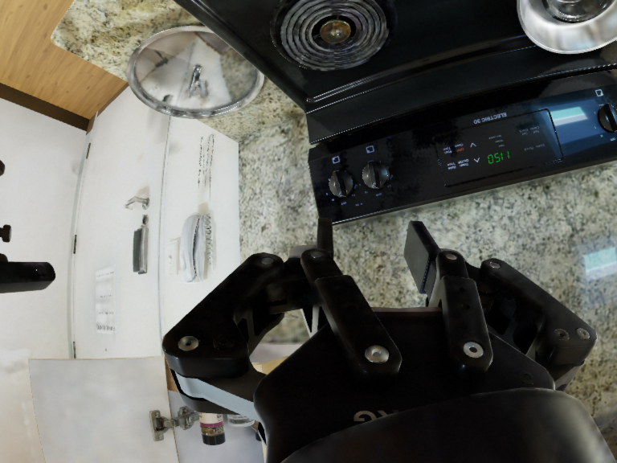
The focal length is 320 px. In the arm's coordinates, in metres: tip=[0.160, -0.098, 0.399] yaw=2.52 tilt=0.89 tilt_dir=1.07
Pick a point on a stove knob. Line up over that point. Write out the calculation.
Stove knob: pixel (370, 177)
Where the gripper would land: above the image
Error right in the image ≈ 0.094 m
Error up in the image ≈ -0.361 m
Image right, in the arm's axes = (cos(yaw), sin(yaw)) = (cos(2.52), sin(2.52)) = (-0.813, 0.582)
Image up, in the arm's axes = (-sin(yaw), cos(yaw)) = (-0.582, -0.813)
Move = error right × image right + error up × image up = 0.094 × (-0.813, 0.582) + (-0.361) × (-0.582, -0.813) = (0.134, 0.348) m
Goal = tip + move = (0.160, -0.098) + (0.134, 0.348) = (0.294, 0.250) m
Length of the move = √(0.134² + 0.348²) = 0.373 m
Lined up before moving (within 0.02 m)? 0.373 ≥ 0.02, so no
